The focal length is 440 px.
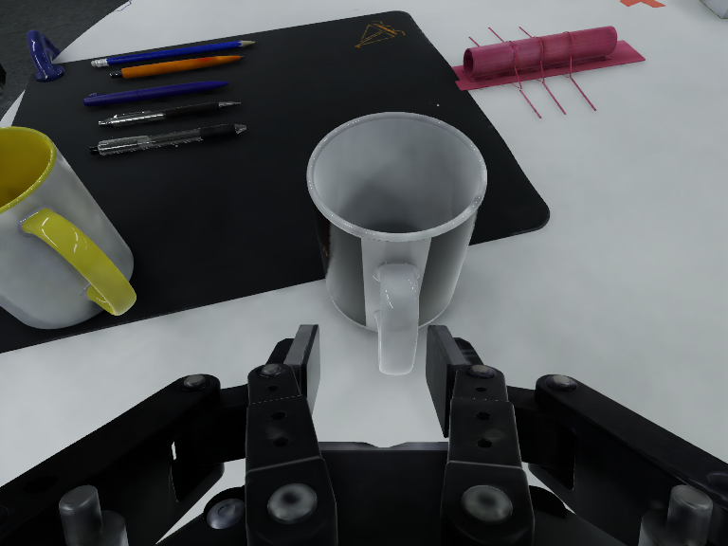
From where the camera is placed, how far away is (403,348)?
0.205 meters

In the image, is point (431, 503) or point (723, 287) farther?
point (723, 287)

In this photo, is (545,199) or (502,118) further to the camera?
(502,118)

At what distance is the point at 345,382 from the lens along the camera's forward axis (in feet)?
0.850

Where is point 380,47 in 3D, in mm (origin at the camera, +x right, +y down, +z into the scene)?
(18, -248, 485)

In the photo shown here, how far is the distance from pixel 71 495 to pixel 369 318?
199 millimetres

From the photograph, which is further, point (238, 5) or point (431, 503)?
point (238, 5)

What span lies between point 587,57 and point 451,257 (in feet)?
1.175

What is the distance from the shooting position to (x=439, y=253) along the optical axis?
0.685 feet

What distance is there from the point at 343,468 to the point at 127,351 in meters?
0.246

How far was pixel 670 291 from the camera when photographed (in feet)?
0.944

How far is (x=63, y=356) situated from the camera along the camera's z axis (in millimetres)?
276

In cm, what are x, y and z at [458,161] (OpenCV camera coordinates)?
(5.1, -6.0, 23.9)

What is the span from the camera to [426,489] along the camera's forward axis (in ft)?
0.241

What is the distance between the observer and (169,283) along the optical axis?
304 millimetres

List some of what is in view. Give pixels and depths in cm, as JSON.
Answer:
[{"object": "clear ballpoint", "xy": [228, 132], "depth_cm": 39.2}, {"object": "pencil", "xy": [137, 57], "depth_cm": 48.0}, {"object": "silver black pen", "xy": [146, 116], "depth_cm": 41.1}, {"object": "blue pen", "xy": [173, 89], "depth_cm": 43.4}]

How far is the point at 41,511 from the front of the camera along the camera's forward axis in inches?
2.66

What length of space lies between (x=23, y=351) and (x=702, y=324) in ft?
1.398
